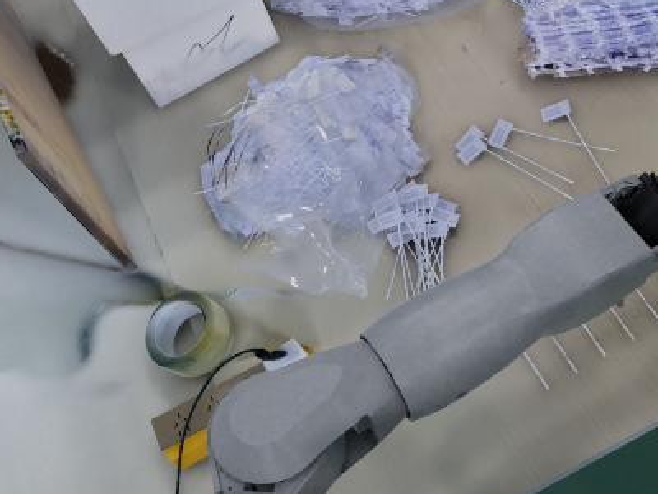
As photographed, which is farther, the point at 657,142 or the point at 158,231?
the point at 158,231

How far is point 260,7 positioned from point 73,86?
1.186 feet

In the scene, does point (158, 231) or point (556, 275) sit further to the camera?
point (158, 231)

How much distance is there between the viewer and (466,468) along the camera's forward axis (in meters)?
1.09

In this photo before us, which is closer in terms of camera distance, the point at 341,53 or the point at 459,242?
the point at 459,242

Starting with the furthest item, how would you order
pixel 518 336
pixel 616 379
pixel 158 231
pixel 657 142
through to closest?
pixel 158 231
pixel 657 142
pixel 616 379
pixel 518 336

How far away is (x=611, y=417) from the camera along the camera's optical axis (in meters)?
1.08

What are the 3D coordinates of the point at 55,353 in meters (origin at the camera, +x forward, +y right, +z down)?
(1.335, -0.373, 0.145)

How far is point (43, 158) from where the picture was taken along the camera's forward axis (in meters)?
1.18

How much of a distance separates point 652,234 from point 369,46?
0.64 meters

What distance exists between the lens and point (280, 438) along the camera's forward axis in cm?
82.4

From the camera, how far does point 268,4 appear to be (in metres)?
1.54

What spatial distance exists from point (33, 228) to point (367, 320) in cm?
55.4

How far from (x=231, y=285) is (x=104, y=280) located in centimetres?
19.8

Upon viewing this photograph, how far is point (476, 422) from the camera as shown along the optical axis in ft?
3.66

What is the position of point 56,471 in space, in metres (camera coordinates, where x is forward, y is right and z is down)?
(1.244, -0.345, 0.286)

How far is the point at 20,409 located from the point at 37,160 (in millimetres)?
363

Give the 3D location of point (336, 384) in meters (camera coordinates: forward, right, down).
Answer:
(0.842, 0.007, 0.120)

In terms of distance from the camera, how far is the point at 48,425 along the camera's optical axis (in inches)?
50.44

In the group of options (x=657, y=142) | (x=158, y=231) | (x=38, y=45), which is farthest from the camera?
(x=38, y=45)

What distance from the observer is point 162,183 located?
142.0cm

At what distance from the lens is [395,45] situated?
1432mm

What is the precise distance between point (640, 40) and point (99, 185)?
80.7 centimetres
